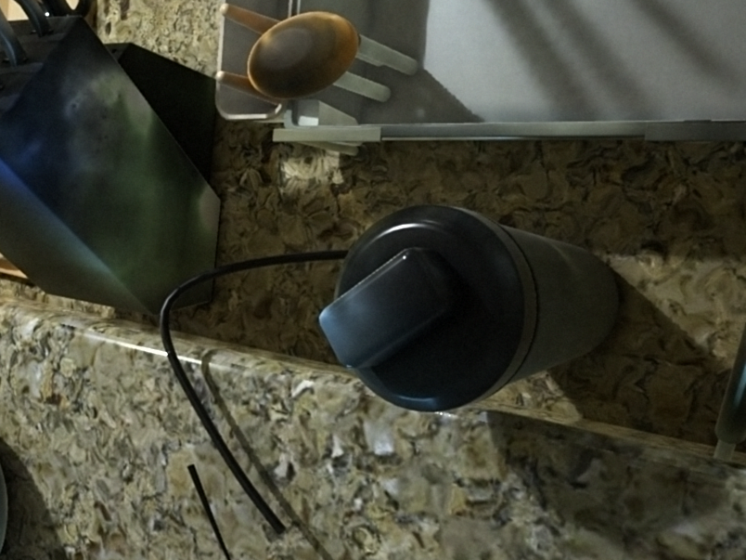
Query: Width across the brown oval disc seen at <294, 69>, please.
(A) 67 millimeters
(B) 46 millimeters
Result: (B) 46 millimeters
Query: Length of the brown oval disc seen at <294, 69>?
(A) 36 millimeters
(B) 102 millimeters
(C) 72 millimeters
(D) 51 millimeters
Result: (C) 72 millimeters
